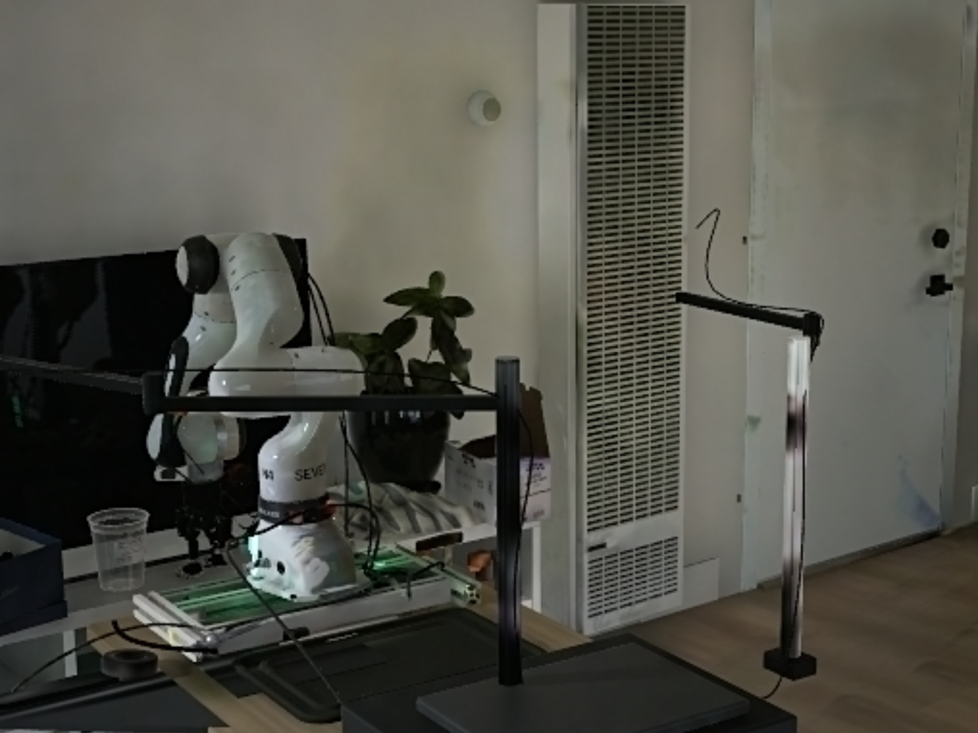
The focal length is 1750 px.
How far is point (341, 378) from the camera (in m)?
2.889
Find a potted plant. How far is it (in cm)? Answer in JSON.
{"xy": [455, 356], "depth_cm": 386.7}
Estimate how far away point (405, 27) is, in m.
4.049
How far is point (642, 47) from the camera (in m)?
4.353
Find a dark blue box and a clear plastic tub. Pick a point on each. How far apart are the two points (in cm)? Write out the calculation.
Dark blue box: at (16, 626), depth ≈ 314.1 cm
Clear plastic tub: at (129, 541), depth ≈ 332.9 cm
Gap in the image plane ≈ 20.4 cm
Depth gap = 332.9 − 314.1 = 18.8 cm
Distance = √(gap in the image plane² + depth gap²) = √(20.4² + 18.8²) = 27.7 cm
